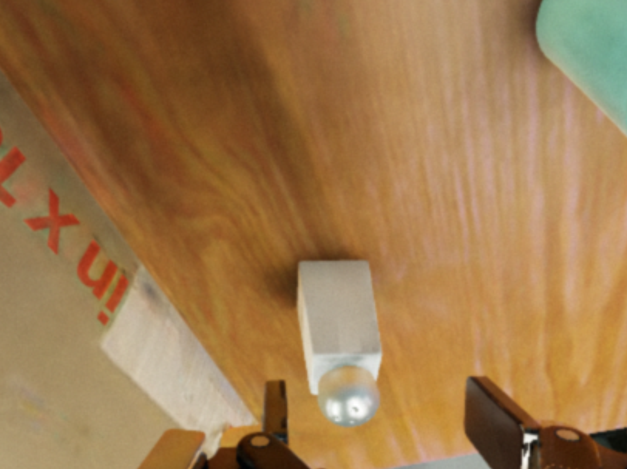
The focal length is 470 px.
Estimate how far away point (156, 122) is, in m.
0.184
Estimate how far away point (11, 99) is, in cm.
21.0
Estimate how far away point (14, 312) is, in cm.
19.4
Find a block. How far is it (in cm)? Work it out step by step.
Location: (321, 304)
Endpoints: (304, 347), (379, 336)
Span in the image = sqrt((379 - 304)^2 + (347 - 336)^2) = 76 px
Real span: about 3.4 cm
Depth = focal length * real span / span in the image = 470 * 3.4 / 76 = 21.0 cm
